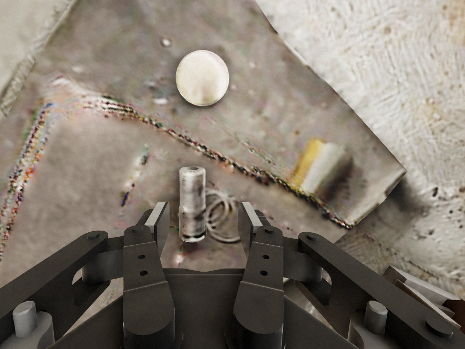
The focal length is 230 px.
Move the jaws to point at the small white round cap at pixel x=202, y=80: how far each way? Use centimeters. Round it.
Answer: Left by 0 cm, then up by 9 cm.
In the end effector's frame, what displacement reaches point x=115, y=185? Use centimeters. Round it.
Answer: Left by 8 cm, then up by 1 cm, then forward by 5 cm.
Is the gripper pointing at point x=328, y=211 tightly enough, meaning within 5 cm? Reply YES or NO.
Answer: NO.
